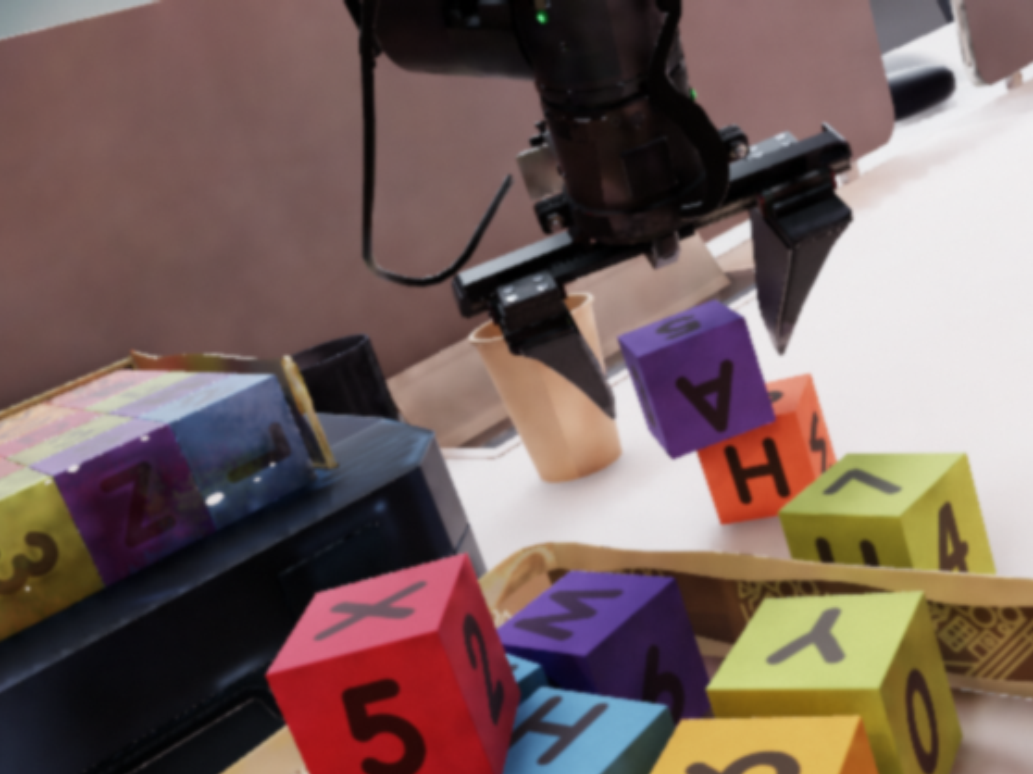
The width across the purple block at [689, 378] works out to six centimetres.
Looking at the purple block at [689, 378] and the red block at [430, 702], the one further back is the purple block.
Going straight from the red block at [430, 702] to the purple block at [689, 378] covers twenty-five centimetres.
